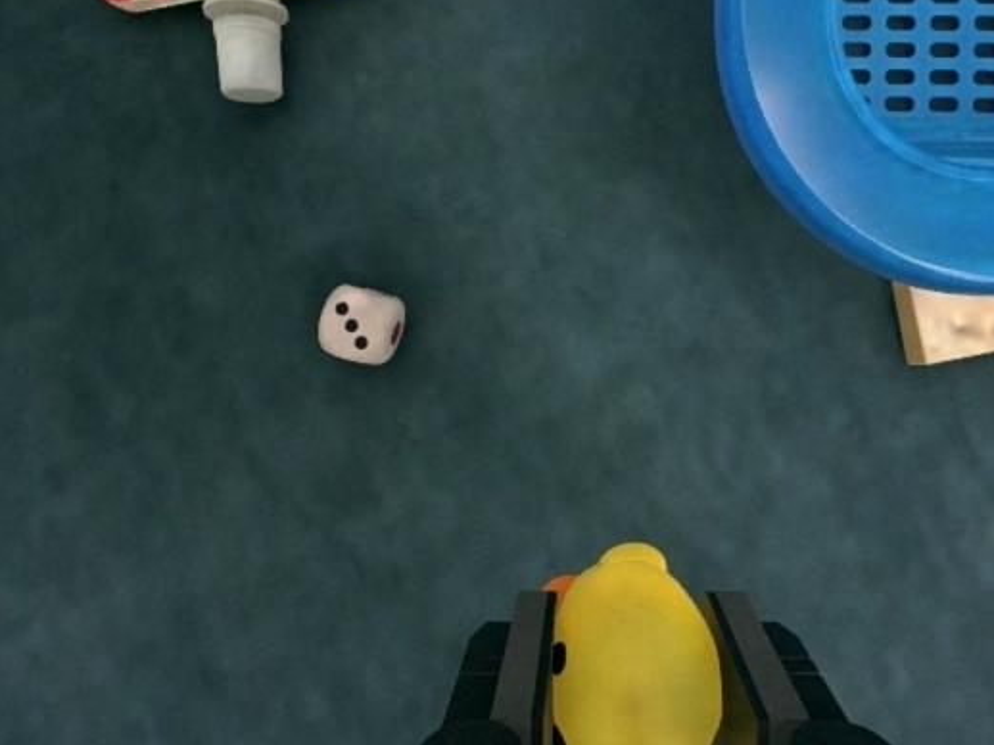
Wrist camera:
Right now, the white die at pixel (352, 336) is 10 centimetres from the gripper tips.
